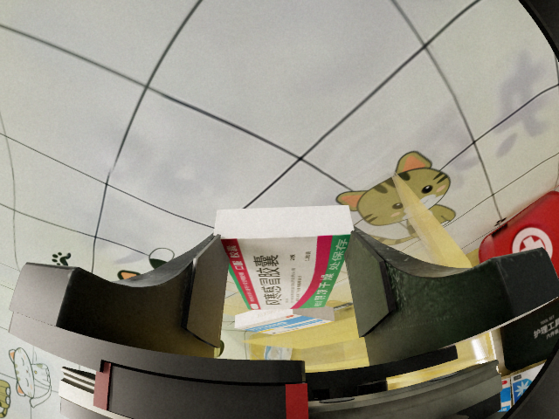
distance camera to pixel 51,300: 0.031 m
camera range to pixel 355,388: 0.063 m
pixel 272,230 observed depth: 0.131 m
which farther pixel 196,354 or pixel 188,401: pixel 196,354
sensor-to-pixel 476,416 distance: 0.023 m
